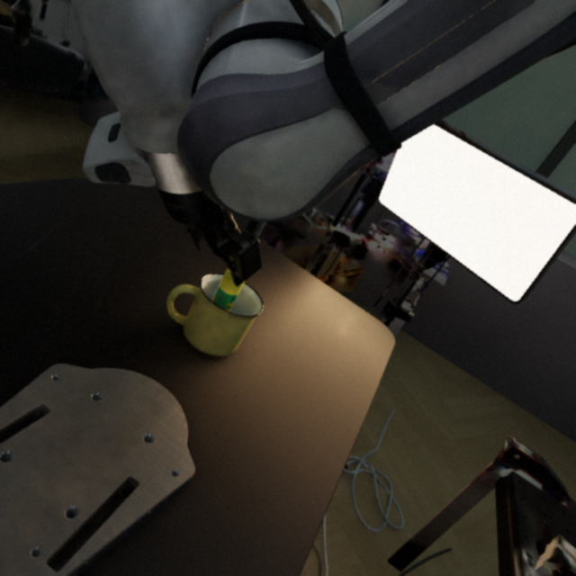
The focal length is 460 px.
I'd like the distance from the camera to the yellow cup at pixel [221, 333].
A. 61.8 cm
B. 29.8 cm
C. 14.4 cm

A

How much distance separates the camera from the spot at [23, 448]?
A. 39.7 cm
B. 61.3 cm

A

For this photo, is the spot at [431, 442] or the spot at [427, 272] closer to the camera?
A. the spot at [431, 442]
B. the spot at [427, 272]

B

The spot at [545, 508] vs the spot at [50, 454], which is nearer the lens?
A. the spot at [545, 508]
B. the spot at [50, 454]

B

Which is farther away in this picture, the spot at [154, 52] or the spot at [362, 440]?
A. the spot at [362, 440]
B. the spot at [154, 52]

A

